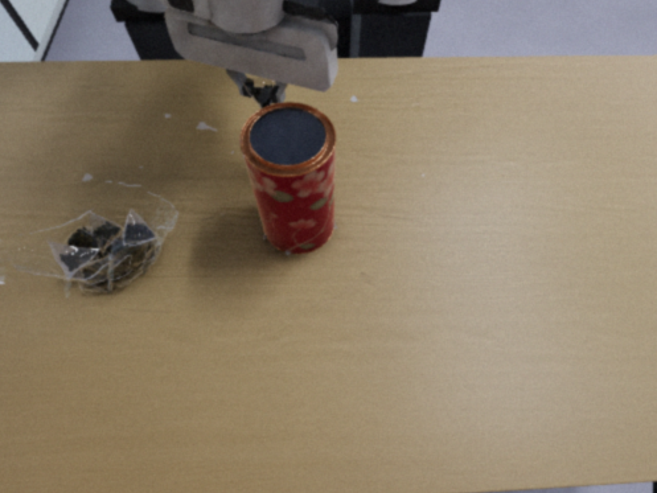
1. Depth difference? point (85, 296) vs. point (266, 443). (in inches)
3 inches
2. Point (175, 87) and the tea bag seen at (105, 229): which one is nearer to the camera?
The tea bag seen at (105, 229)
3. Of the clear bag seen at (159, 214) and point (311, 103), which one is farther from the camera?
Point (311, 103)
4. From the camera's point of view, is point (291, 44) more than 40 inches away? Yes or no?
No
5. Which of point (635, 79) or point (600, 324) is the shorter distance from the camera?
Point (600, 324)
6. How distant is point (291, 44) from the clear bag seen at (159, 214), in inches?
11 inches
7. Compute the norm of the vector from point (600, 324) to the tea bag seen at (105, 229). (in inches)
26 inches
